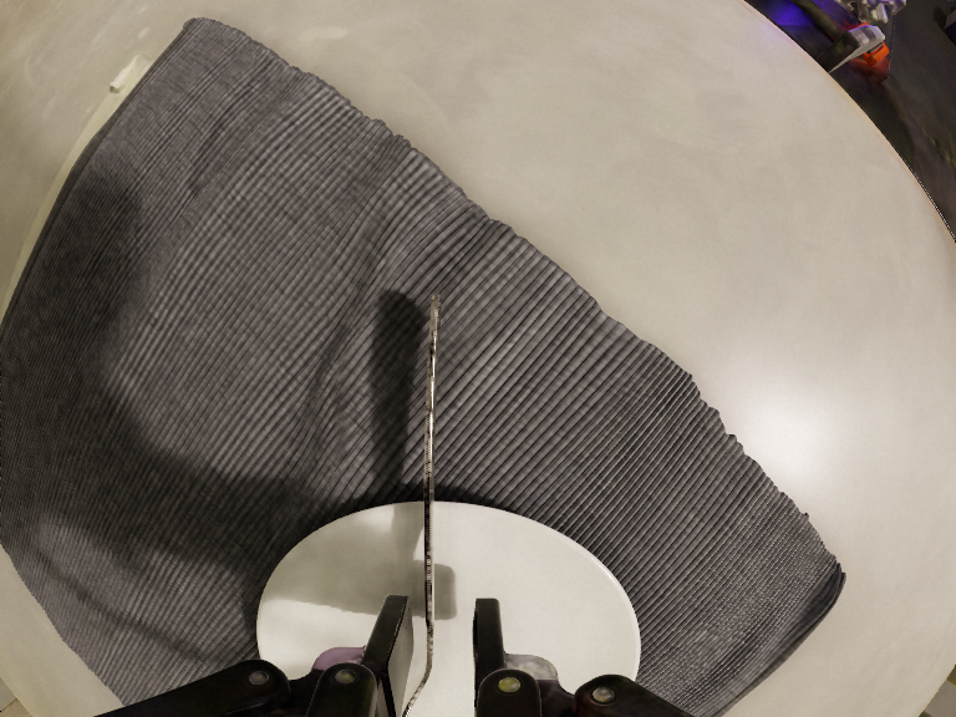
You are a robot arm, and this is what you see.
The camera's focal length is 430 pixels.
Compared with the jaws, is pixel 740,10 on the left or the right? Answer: right
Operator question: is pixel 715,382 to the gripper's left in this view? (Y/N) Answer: N
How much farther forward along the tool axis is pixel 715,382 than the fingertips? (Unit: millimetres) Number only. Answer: 24
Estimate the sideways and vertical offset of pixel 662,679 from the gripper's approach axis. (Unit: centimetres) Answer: right: 8.7, down: 5.4
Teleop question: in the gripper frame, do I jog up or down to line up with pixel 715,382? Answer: up
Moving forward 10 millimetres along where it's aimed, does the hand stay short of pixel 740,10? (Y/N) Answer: Y
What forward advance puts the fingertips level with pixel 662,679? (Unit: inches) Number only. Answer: 0.8
